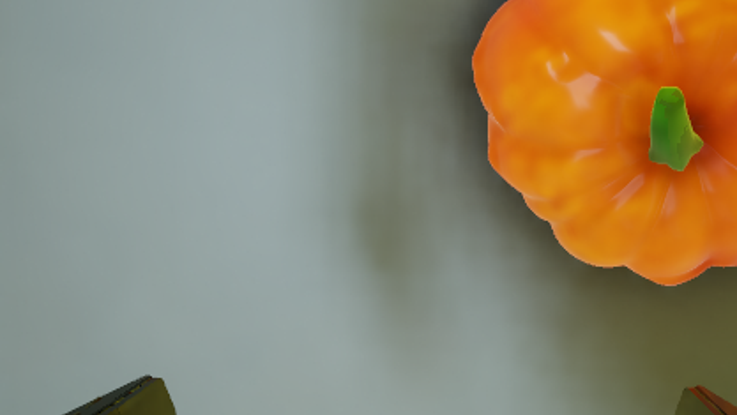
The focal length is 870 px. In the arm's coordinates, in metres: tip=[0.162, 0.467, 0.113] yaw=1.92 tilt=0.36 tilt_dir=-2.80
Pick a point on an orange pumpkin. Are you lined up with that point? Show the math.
Orange pumpkin: pixel (649, 181)
Where the gripper would land: (437, 178)
Gap right in the picture ≈ 0.044 m
Gap up in the picture ≈ 0.017 m
Picture right, in the arm's axes = (cos(yaw), sin(yaw)) = (cos(1.92), sin(1.92)) = (-0.342, 0.940)
Picture up, in the arm's axes = (-sin(yaw), cos(yaw)) = (-0.940, -0.342)
Move = gap right × picture right + gap up × picture up = 0.044 × (-0.342, 0.940) + 0.017 × (-0.940, -0.342) = (-0.031, 0.036) m
Target = tip + move = (0.162, 0.467) + (-0.031, 0.036) = (0.131, 0.503) m
Distance to move = √((-0.031)² + 0.036²) = 0.048 m
Lined up (within 0.02 m)? 0.048 ≥ 0.02, so no
